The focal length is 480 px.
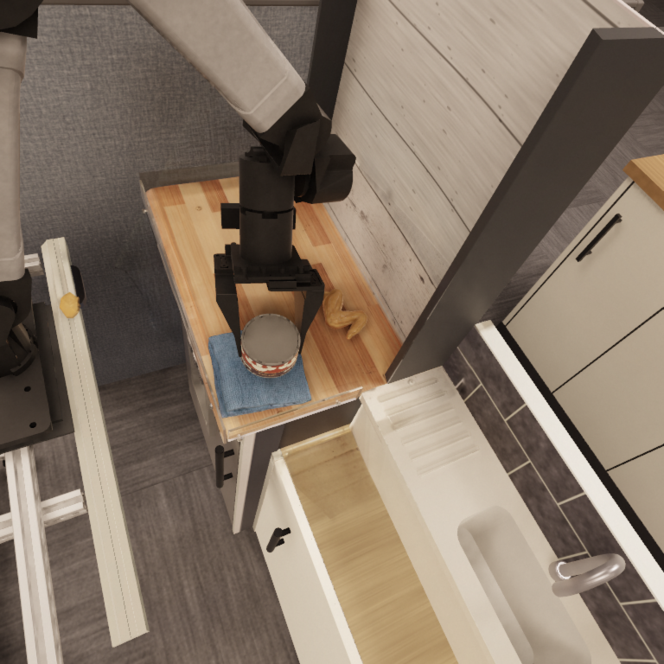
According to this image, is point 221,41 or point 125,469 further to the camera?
point 125,469

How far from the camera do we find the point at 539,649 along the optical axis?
1.773ft

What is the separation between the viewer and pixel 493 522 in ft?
1.852

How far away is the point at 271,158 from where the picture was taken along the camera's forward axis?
1.477ft

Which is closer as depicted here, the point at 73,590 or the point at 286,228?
the point at 286,228

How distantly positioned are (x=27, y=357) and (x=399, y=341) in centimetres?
42.3

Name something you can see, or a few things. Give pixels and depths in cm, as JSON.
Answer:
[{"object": "yellow brown chicken wing", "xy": [335, 305], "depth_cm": 61.9}]

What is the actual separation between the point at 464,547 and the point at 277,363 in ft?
1.112

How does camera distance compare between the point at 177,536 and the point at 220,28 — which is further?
the point at 177,536

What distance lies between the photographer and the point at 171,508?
102.4cm

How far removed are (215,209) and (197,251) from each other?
0.085m

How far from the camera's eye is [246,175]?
1.542ft

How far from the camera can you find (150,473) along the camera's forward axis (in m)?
1.054

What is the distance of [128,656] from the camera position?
876 mm

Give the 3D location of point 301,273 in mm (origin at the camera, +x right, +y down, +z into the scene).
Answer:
(-33, -62, 507)

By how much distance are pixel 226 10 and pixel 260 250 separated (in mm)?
224

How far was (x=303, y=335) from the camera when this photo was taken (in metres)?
0.536

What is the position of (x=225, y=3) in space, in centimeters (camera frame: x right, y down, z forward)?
(-7.0, -21.4, 31.3)
